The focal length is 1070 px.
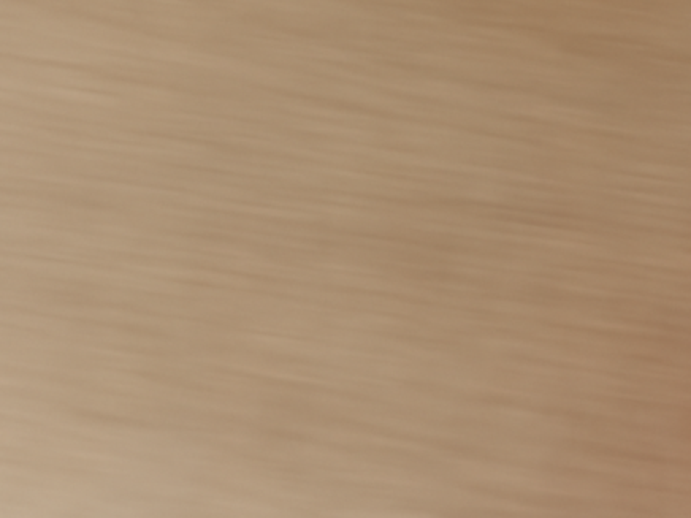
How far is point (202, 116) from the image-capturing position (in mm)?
248

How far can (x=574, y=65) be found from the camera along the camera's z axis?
0.25 m

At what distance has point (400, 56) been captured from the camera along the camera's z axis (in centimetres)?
24.9

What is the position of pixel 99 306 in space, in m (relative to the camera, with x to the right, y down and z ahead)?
(-0.056, 0.011, 0.245)

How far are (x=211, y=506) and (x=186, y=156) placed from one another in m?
0.08

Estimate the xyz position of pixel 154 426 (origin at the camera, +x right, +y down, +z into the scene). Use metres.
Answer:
(-0.043, 0.038, 0.243)

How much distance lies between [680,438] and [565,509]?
31 mm

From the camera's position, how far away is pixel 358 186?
247mm

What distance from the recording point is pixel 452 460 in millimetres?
242

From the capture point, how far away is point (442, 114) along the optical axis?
0.25m

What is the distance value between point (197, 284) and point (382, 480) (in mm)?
61

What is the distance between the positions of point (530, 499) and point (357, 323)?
0.183ft

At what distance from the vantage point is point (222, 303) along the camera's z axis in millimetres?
245

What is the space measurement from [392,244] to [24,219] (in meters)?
0.09

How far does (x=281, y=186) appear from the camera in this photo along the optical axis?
247 mm

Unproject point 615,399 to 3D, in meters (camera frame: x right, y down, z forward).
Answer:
(0.062, 0.032, 0.243)

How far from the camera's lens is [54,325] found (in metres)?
0.24

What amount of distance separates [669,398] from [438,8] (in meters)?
0.10
